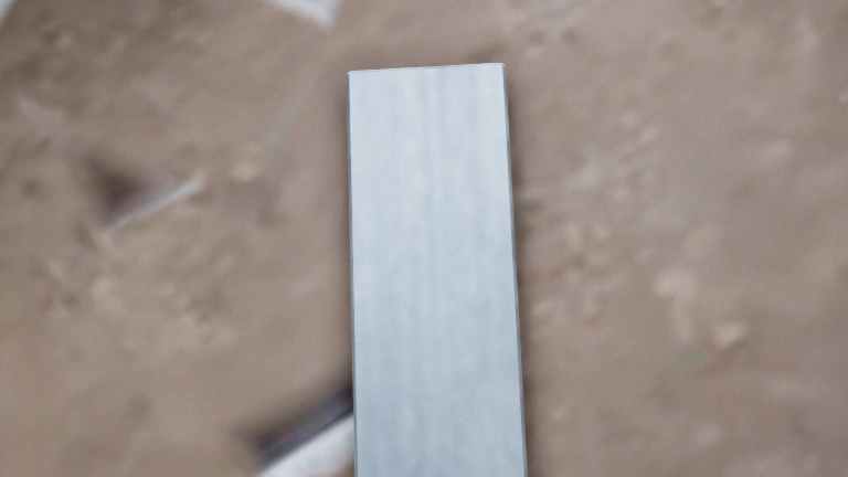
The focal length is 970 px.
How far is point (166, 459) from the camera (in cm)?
14.1
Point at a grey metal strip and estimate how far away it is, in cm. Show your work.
Pixel: (428, 328)
Opposite edges: (351, 273), (516, 269)
Size in pixels = √((516 − 351)² + (273 − 269)²) = 165 px
Real size ≈ 2.4 cm
Depth = focal length × real size ÷ size in pixels = 970 × 2.4 ÷ 165 = 14.1 cm
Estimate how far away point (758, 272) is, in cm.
14.1
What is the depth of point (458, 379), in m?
0.14
